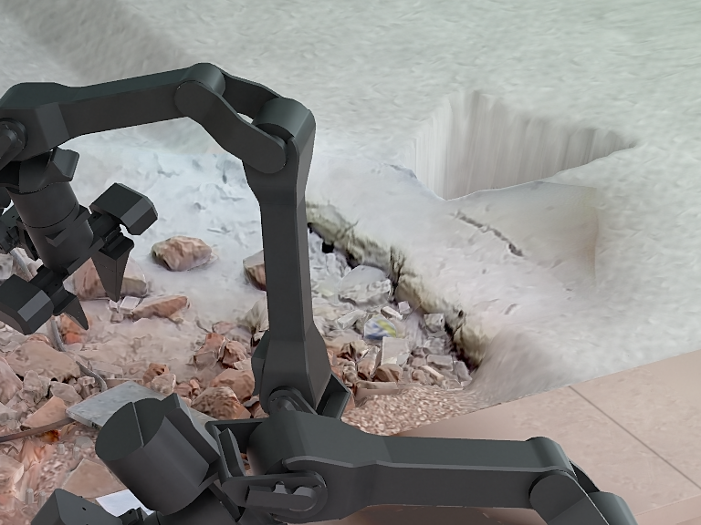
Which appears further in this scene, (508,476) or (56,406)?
(56,406)

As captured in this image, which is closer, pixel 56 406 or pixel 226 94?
pixel 226 94

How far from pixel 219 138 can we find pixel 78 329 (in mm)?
610

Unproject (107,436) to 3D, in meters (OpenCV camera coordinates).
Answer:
(-0.166, 0.119, 1.735)

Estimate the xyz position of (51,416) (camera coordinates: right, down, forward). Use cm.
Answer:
(-31.5, 16.2, 267.9)

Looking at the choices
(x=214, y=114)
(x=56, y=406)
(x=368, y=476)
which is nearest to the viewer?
(x=368, y=476)

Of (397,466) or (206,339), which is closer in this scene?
(397,466)

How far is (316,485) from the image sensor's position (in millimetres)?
1734

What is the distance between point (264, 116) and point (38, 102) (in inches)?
8.49

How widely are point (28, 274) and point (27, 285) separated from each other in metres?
0.483

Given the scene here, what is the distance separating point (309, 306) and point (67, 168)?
267mm

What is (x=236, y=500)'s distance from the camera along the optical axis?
68.02 inches

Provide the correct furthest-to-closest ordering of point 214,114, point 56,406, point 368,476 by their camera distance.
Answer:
point 56,406 → point 214,114 → point 368,476

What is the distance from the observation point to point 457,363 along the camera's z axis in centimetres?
288.1

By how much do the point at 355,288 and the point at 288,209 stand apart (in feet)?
2.101

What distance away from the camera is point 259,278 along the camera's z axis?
2.983 metres

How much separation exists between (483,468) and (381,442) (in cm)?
7.4

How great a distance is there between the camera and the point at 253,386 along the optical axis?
275.4 cm

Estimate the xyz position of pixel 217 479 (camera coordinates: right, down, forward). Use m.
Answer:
(-0.092, 0.151, 1.760)

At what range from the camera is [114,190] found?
2.539m

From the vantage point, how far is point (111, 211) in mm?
2518

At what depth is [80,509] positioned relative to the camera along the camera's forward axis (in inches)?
69.21

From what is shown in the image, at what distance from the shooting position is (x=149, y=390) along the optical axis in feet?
8.958
